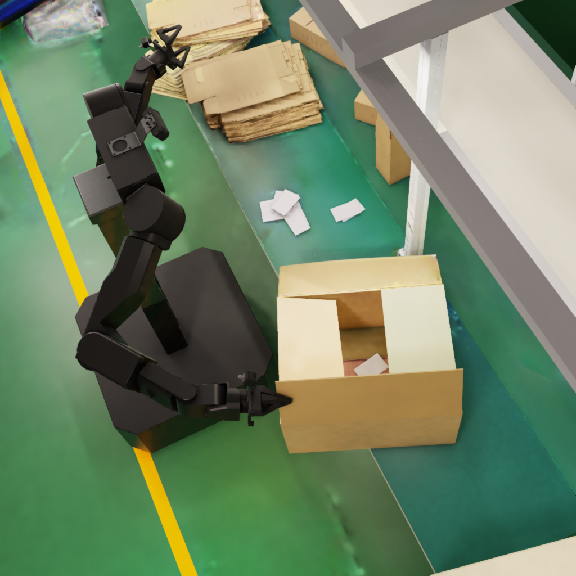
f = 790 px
By my estimate, the flat folded box at (257, 23) is 9.3 ft from the camera.
The surface at (89, 247) lies at roughly 11.2 ft from the camera.
Measured from the camera, the large open brown carton at (365, 310) is 7.2 ft away.
Of the surface at (266, 66) and the surface at (16, 306), the more remote from the camera is the surface at (16, 306).
The vector from the large open brown carton at (365, 310) to the flat folded box at (257, 23) has a length of 4.1 ft.
The camera sees the flattened brown cardboard box at (233, 83) at a depth of 8.8 ft.
Between the flattened brown cardboard box at (233, 83) and the surface at (220, 491), the distance is 4.7 ft.
From the viewpoint of this photo, the surface at (305, 237) is 8.1 ft away.
